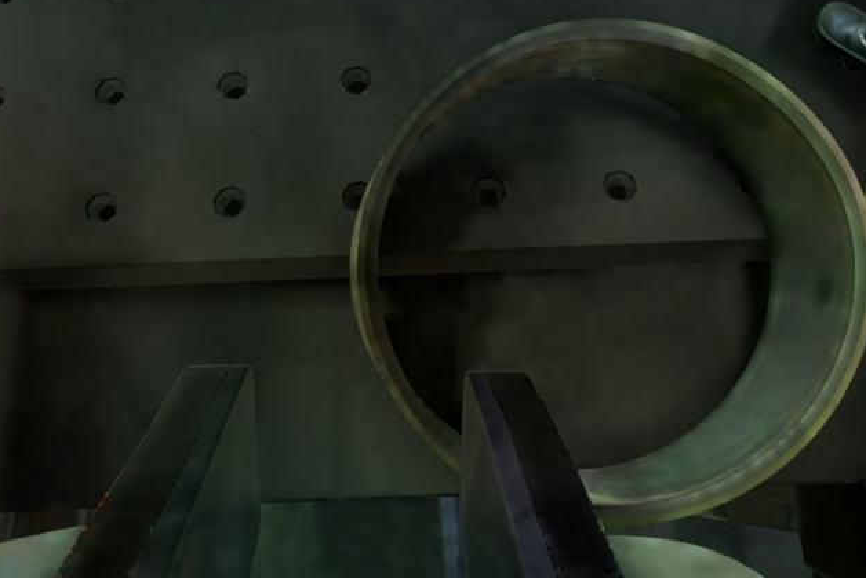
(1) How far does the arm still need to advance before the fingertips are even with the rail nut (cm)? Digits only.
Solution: 8.3
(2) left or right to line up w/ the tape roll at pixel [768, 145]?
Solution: right
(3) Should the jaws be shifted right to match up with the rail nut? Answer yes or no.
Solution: yes
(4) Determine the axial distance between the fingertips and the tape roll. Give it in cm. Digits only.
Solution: 5.4
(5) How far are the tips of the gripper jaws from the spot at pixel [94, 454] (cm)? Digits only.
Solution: 8.4
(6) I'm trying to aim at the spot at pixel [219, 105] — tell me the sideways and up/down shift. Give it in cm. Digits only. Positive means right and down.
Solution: [-3.1, -3.1]
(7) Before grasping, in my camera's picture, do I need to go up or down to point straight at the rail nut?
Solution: up
